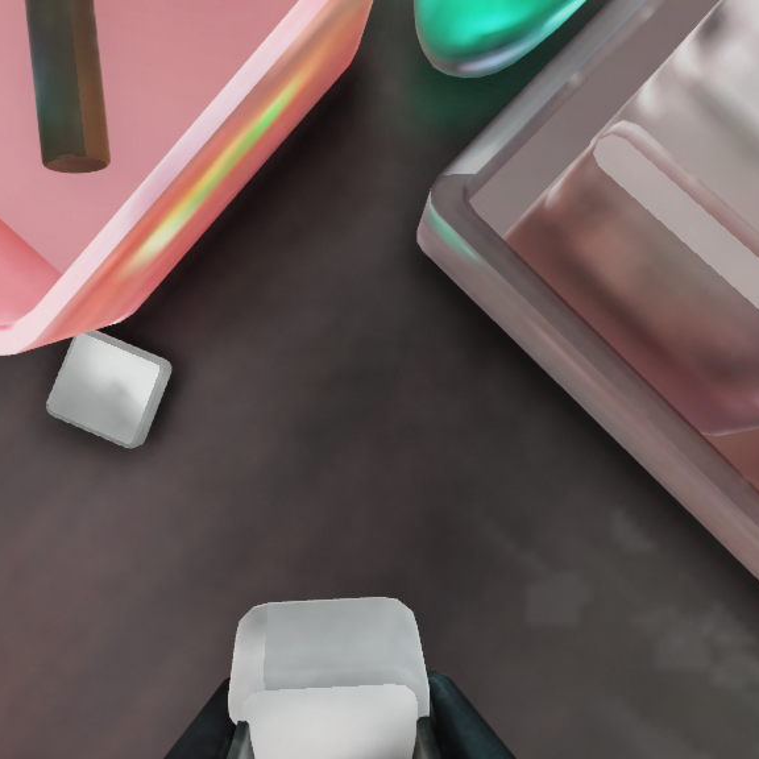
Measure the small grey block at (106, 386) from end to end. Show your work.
True size ~ 2.1 cm
Endpoints: (60, 367), (157, 408)
Apparent size = sqrt((157 - 60)**2 + (408 - 367)**2) = 105 px
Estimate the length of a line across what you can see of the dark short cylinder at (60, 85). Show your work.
True size ~ 1.3 cm
Endpoints: (34, 88), (102, 81)
Apparent size = sqrt((102 - 34)**2 + (88 - 81)**2) = 68 px
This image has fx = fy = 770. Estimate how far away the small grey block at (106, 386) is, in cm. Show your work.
Depth = focal length * true size / apparent size = 770 * 2.1 / 105 = 15.4 cm
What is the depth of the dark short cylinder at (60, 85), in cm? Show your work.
Depth = focal length * true size / apparent size = 770 * 1.3 / 68 = 14.7 cm
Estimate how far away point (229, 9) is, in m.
0.153
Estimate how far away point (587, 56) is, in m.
0.113
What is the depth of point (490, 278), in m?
0.123
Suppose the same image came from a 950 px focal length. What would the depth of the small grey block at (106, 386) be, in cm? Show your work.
Depth = focal length * true size / apparent size = 950 * 2.1 / 105 = 19.0 cm
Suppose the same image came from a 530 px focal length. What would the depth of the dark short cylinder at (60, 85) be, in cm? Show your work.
Depth = focal length * true size / apparent size = 530 * 1.3 / 68 = 10.1 cm
